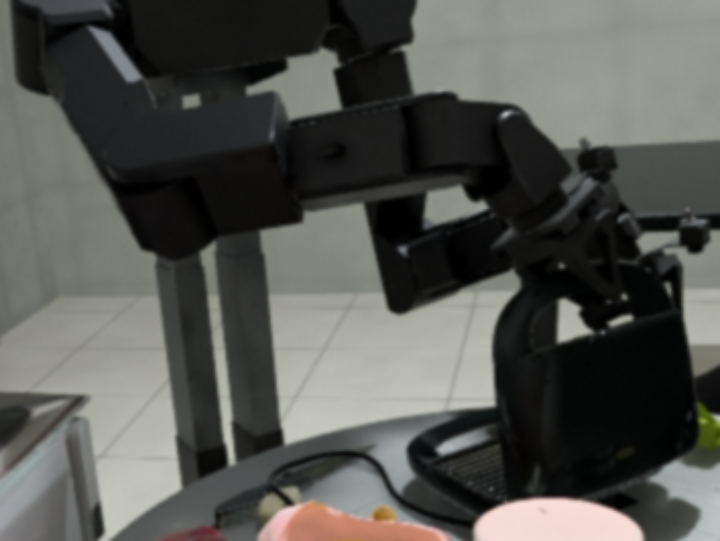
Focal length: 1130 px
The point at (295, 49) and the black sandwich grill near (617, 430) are 0.64 m apart.
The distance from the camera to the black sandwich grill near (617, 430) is 1.07 m.
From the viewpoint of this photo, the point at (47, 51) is 1.24 m away.
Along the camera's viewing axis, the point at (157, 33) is 1.33 m out.
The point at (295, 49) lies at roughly 1.43 m from the camera.
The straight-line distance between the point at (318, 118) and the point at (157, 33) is 0.39 m.
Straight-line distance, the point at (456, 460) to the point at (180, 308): 0.54 m.
